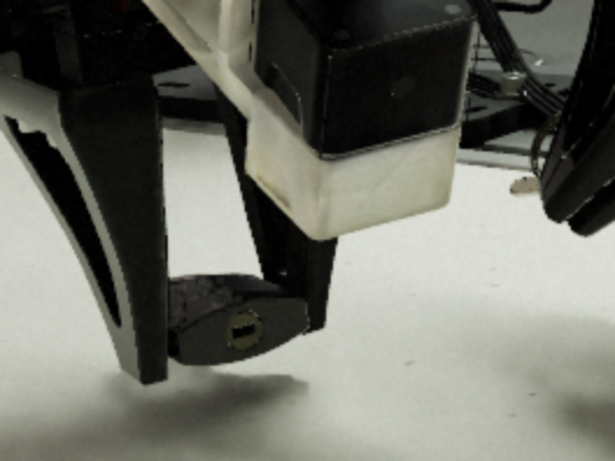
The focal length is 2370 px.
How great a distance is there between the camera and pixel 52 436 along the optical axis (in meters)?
0.523

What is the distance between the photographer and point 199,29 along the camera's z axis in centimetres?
44.4

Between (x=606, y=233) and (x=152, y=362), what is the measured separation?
0.171 meters

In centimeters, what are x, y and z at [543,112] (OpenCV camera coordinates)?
(7.6, -3.8, 76.4)

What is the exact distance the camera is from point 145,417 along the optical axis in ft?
1.736

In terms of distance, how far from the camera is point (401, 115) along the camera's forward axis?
42.1cm

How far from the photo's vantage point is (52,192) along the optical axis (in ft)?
1.722

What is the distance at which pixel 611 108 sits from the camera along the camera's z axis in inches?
19.37

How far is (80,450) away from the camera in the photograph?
0.512 m

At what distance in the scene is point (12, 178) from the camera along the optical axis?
78.9cm

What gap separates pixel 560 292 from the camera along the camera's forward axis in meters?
0.592

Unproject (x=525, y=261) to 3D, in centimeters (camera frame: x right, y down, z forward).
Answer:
(5.7, 0.8, 62.3)

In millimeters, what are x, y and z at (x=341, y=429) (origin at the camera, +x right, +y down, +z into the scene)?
(7, 43, 508)
